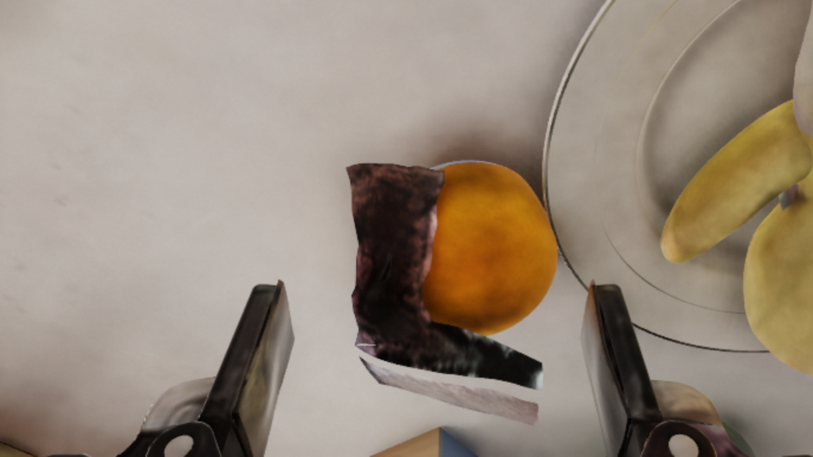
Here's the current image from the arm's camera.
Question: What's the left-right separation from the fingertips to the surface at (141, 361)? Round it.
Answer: 5 inches to the left

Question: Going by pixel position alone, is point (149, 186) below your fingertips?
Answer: no

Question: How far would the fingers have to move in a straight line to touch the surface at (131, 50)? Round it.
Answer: ~4 inches

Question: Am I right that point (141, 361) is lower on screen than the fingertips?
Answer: yes

